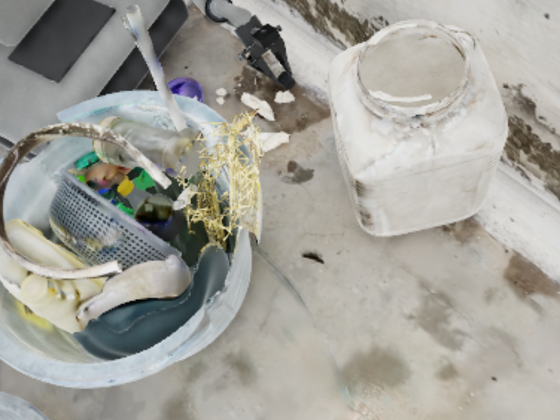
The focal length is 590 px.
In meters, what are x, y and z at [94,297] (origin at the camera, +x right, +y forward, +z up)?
(-0.283, 0.899, -0.133)

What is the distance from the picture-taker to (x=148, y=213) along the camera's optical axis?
1.01 meters

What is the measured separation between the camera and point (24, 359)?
86.1 cm

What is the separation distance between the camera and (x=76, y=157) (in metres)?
1.11

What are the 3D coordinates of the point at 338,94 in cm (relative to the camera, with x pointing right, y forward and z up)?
(8.6, 86.6, 16.9)

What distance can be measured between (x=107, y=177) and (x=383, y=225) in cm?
50.8

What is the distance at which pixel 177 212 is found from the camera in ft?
3.33

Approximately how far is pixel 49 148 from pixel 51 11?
0.36 metres

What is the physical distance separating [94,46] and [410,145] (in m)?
0.71

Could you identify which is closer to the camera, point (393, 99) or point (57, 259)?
point (393, 99)

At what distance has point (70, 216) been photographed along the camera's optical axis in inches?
38.00

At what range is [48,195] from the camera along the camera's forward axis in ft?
3.64

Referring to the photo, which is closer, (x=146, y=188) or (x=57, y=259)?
(x=57, y=259)

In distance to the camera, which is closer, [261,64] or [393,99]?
[393,99]

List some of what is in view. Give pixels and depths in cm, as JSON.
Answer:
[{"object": "yellow mesh", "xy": [242, 122], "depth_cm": 87.2}, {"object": "large square jar", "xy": [432, 78], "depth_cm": 103.6}]

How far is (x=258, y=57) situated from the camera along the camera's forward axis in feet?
3.97

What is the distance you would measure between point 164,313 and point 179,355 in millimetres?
65

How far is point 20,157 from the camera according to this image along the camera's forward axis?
3.054ft
